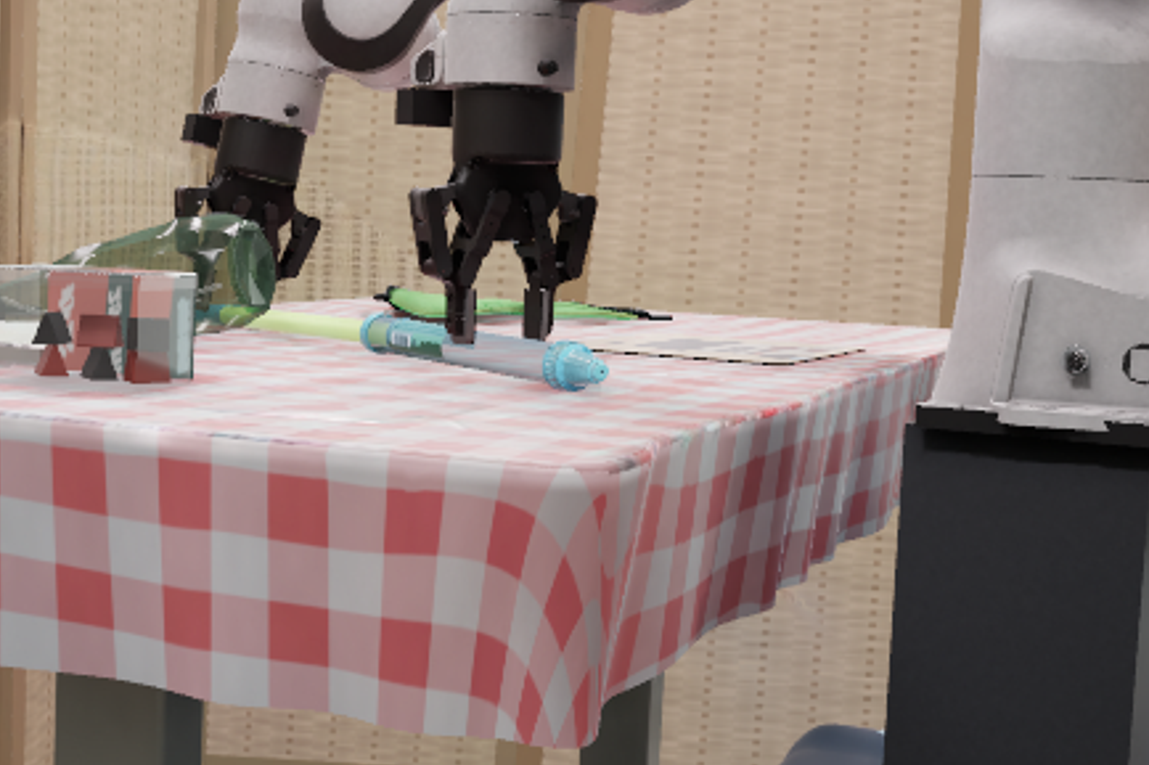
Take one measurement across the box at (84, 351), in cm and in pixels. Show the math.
Real span ~ 5.7 cm
Edges: (83, 388), (86, 288)
Span in the image = sqrt((86 - 83)**2 + (388 - 288)**2) = 100 px
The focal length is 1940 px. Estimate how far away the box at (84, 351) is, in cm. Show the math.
Depth = focal length * real span / span in the image = 1940 * 5.7 / 100 = 110.6 cm
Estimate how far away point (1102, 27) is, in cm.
111.2
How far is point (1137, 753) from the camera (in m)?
1.13
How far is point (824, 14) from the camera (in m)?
2.54
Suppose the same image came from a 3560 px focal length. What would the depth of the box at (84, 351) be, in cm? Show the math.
Depth = focal length * real span / span in the image = 3560 * 5.7 / 100 = 202.9 cm
